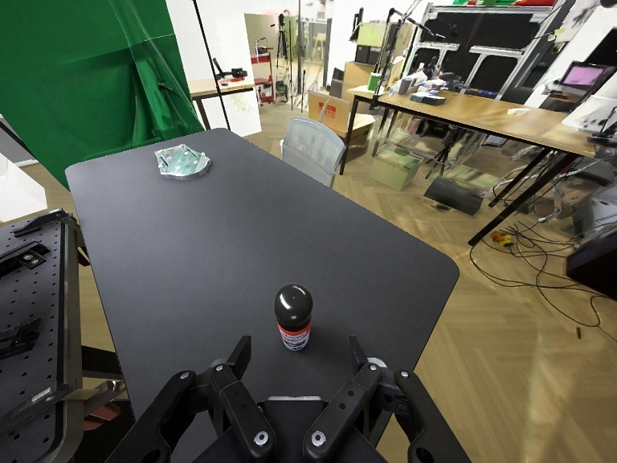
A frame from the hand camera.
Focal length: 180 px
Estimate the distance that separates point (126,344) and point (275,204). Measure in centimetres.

I'd say 48 centimetres.

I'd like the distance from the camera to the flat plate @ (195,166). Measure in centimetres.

The flat plate @ (195,166) sits about 74 centimetres away.

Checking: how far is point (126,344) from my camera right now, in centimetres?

It's 35 centimetres away.

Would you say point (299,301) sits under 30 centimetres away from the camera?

Yep.

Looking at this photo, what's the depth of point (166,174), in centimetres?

Its depth is about 70 centimetres.

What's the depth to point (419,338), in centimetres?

Roughly 37 centimetres from the viewpoint.

